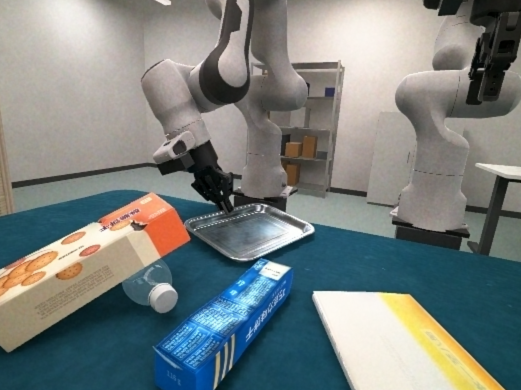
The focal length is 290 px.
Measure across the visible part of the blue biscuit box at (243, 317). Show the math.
Actual size ≈ 21.0 cm
Edges: (160, 387), (292, 276)
Size in pixels = √((292 - 160)² + (387 - 276)²) = 172 px
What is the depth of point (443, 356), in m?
0.311
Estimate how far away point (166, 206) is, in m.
0.376
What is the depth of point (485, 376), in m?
0.290
